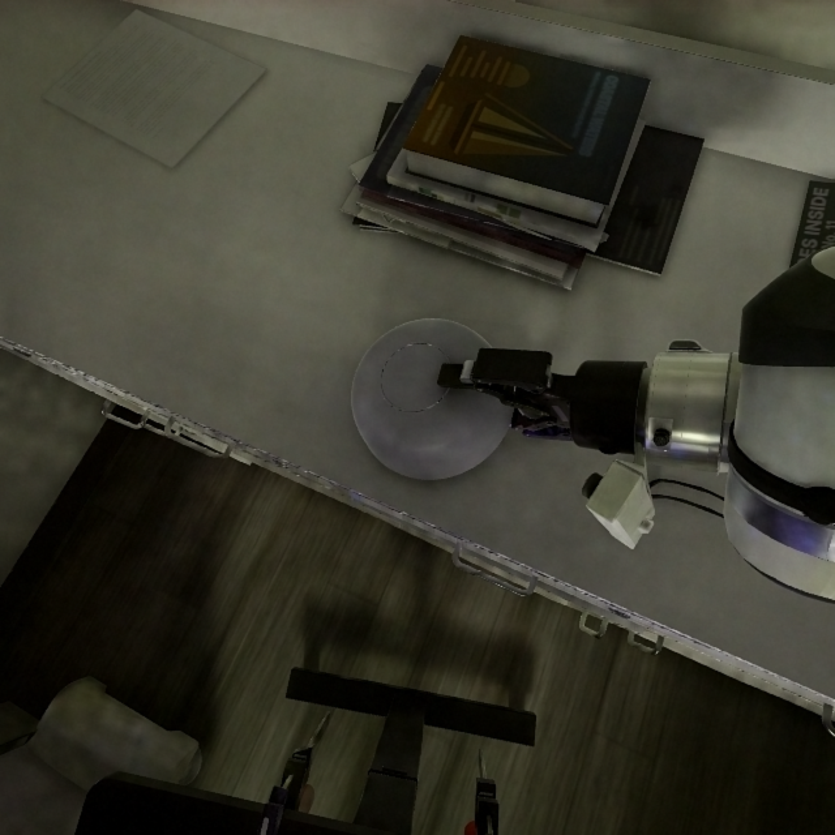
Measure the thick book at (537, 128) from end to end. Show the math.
Real span ≈ 23.7 cm
Edge pixels: (428, 96), (626, 154)
Apparent span = √((626 − 428)² + (154 − 96)²) = 206 px
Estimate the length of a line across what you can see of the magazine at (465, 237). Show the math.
Real span ≈ 27.1 cm
Edge pixels: (357, 199), (565, 272)
Apparent span = √((565 − 357)² + (272 − 199)²) = 220 px
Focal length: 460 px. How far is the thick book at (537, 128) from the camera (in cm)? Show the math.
Distance from the camera = focal length × real span ÷ apparent span = 460 × 23.7 ÷ 206 = 52.9 cm
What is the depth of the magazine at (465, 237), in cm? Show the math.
Distance from the camera = focal length × real span ÷ apparent span = 460 × 27.1 ÷ 220 = 56.7 cm
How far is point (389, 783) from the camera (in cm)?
68.2
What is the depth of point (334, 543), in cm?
131.6
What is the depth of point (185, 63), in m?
0.699
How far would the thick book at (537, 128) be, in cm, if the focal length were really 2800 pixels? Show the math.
Distance from the camera = focal length × real span ÷ apparent span = 2800 × 23.7 ÷ 206 = 322.1 cm
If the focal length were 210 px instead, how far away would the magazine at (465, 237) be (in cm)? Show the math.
Distance from the camera = focal length × real span ÷ apparent span = 210 × 27.1 ÷ 220 = 25.9 cm
